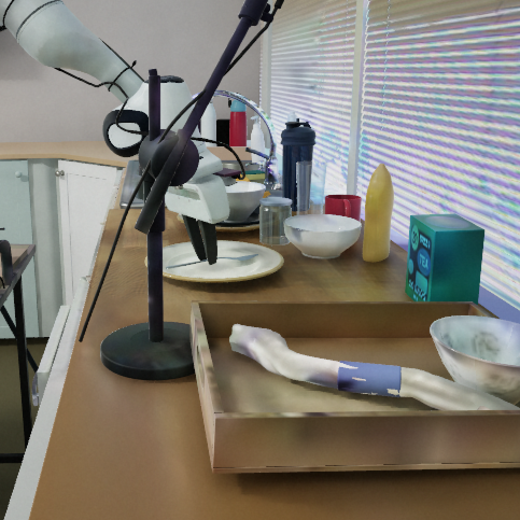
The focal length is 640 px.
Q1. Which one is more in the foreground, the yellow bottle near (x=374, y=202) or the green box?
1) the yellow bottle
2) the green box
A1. 2

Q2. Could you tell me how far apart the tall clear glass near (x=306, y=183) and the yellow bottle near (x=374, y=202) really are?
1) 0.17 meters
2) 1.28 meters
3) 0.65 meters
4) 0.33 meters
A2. 4

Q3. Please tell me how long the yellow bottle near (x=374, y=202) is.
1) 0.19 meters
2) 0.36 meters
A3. 1

